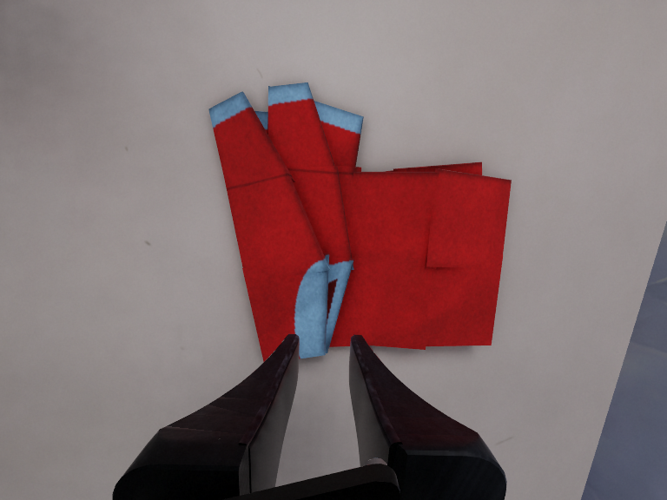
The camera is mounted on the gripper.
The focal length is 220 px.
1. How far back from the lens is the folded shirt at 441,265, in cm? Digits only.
18.8
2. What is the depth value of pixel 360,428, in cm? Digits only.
7.9
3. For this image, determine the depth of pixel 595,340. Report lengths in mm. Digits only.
257
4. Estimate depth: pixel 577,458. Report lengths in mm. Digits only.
272
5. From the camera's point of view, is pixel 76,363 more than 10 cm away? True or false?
True.
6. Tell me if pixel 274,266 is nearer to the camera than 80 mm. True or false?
False.
